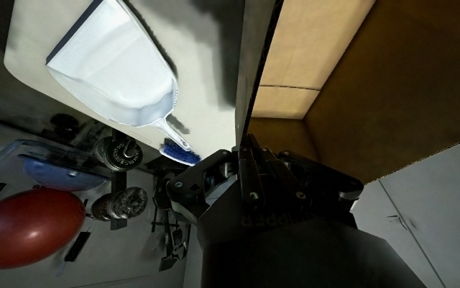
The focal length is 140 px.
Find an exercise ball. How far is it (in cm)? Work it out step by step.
Location: (39, 217)
Endpoints: (42, 188), (42, 259)
Size in pixels = 259 - 188 = 71 px
Physical size: about 53.8 cm
Depth = focal length * physical size / size in pixels = 140 * 53.8 / 71 = 106.1 cm
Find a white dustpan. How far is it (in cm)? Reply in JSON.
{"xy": [121, 78], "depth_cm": 32.9}
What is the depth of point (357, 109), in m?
0.231
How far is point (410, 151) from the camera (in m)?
0.166
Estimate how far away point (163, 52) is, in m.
0.287
